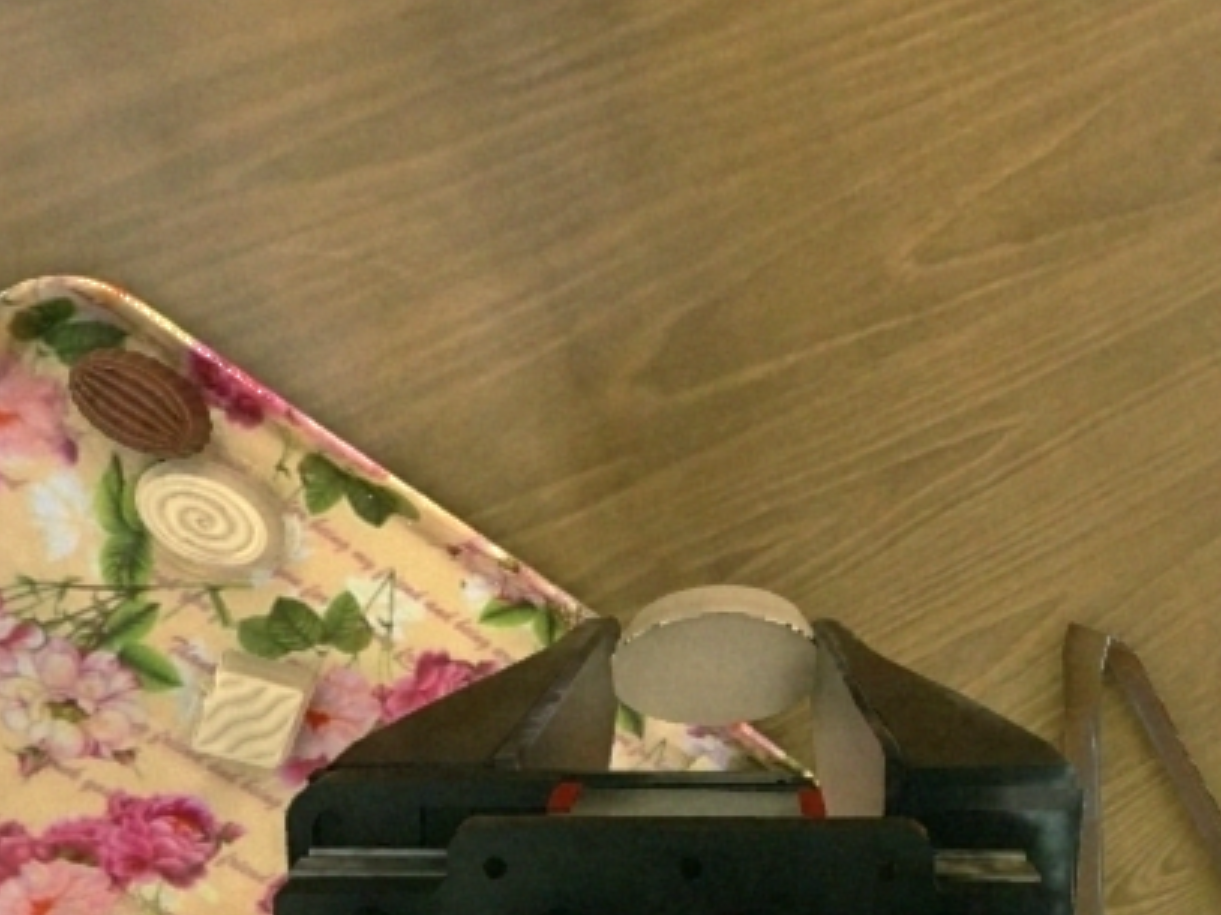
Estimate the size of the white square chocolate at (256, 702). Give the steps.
Actual size ≈ 3.0 cm
Endpoints: (234, 761), (272, 660)
Size in pixels = √((272 - 234)² + (761 - 660)²) = 108 px
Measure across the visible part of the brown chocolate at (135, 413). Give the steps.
Actual size ≈ 2.5 cm
Endpoints: (120, 443), (161, 363)
Size in pixels = √((161 - 120)² + (443 - 363)²) = 90 px
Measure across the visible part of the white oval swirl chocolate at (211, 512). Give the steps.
Actual size ≈ 2.7 cm
Endpoints: (189, 557), (232, 471)
Size in pixels = √((232 - 189)² + (557 - 471)²) = 96 px
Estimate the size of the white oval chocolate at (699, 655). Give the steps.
Actual size ≈ 3.8 cm
Endpoints: (612, 655), (815, 655)
Size in pixels = 815 - 612 = 203 px
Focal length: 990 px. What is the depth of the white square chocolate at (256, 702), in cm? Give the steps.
Distance from the camera = focal length × actual size / size in pixels = 990 × 3.0 / 108 = 27.5 cm
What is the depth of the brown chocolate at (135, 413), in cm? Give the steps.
Distance from the camera = focal length × actual size / size in pixels = 990 × 2.5 / 90 = 27.5 cm
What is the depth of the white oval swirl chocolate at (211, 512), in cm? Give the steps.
Distance from the camera = focal length × actual size / size in pixels = 990 × 2.7 / 96 = 27.8 cm
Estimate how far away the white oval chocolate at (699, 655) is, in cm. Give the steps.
Distance from the camera = focal length × actual size / size in pixels = 990 × 3.8 / 203 = 18.5 cm
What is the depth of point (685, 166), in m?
0.321
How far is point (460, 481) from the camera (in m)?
0.311
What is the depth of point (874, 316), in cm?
34.9
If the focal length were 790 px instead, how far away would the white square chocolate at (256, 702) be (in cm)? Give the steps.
Distance from the camera = focal length × actual size / size in pixels = 790 × 3.0 / 108 = 21.9 cm
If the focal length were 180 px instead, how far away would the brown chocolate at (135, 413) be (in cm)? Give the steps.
Distance from the camera = focal length × actual size / size in pixels = 180 × 2.5 / 90 = 5.0 cm
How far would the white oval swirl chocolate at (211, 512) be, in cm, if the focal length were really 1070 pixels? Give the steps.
Distance from the camera = focal length × actual size / size in pixels = 1070 × 2.7 / 96 = 30.1 cm
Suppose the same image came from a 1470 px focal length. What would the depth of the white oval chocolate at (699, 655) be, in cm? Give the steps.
Distance from the camera = focal length × actual size / size in pixels = 1470 × 3.8 / 203 = 27.5 cm
